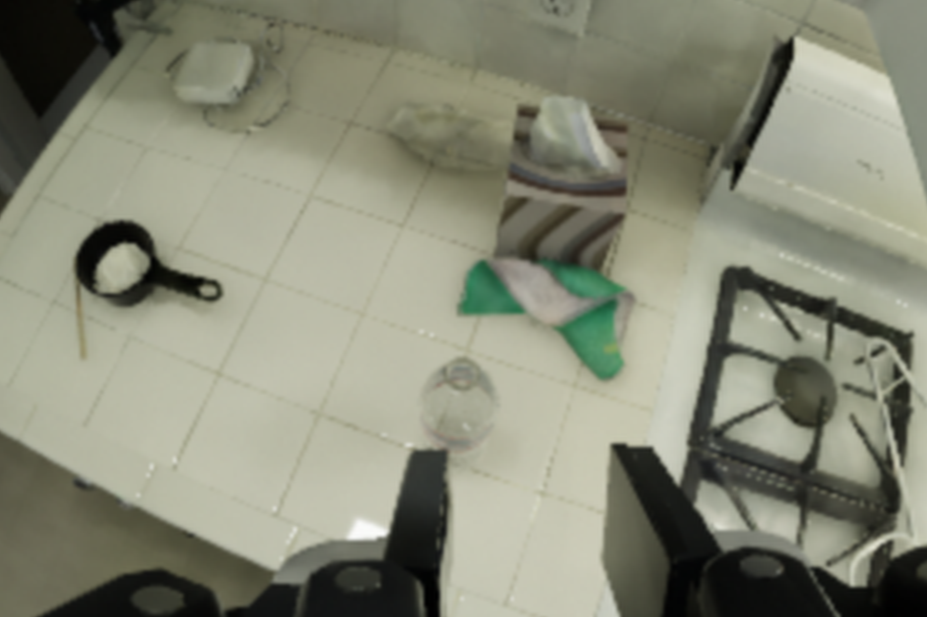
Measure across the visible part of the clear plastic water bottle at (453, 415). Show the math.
Physical size ~ 5.6 cm
Endpoints: (420, 415), (496, 415)
Size in the image = 496 - 420 = 76 px
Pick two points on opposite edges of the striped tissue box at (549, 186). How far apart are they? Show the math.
Physical size ~ 11.2 cm
Endpoints: (504, 180), (626, 198)
Size in the image = sqrt((626 - 504)**2 + (198 - 180)**2) = 123 px
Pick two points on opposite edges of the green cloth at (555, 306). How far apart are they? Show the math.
Physical size ~ 17.1 cm
Endpoints: (470, 267), (623, 338)
Size in the image = sqrt((623 - 470)**2 + (338 - 267)**2) = 169 px
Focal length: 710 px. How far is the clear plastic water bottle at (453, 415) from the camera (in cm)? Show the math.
Depth = focal length * physical size / size in the image = 710 * 5.6 / 76 = 52.3 cm
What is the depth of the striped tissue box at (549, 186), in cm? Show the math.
Depth = focal length * physical size / size in the image = 710 * 11.2 / 123 = 64.7 cm
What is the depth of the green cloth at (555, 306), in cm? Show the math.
Depth = focal length * physical size / size in the image = 710 * 17.1 / 169 = 71.8 cm
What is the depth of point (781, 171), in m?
0.647
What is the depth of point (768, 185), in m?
0.660
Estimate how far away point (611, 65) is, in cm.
78.0
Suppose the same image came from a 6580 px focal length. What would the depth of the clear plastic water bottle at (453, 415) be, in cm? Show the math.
Depth = focal length * physical size / size in the image = 6580 * 5.6 / 76 = 484.8 cm
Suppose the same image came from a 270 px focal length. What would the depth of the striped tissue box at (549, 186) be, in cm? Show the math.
Depth = focal length * physical size / size in the image = 270 * 11.2 / 123 = 24.6 cm
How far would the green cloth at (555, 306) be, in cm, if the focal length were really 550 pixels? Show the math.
Depth = focal length * physical size / size in the image = 550 * 17.1 / 169 = 55.7 cm
